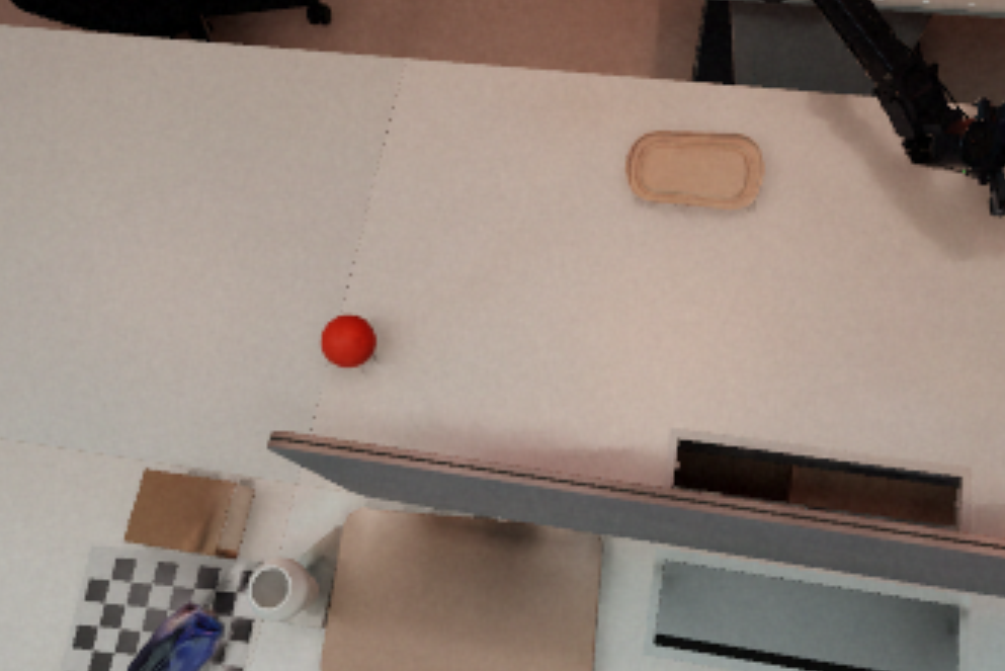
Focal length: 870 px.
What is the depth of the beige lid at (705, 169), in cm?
129.6
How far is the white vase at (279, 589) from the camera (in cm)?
106.6
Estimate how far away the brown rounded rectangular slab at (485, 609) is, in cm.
114.6
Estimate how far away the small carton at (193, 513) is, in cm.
111.6
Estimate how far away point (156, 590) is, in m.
1.18
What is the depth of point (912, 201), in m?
1.26
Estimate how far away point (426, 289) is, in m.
1.28
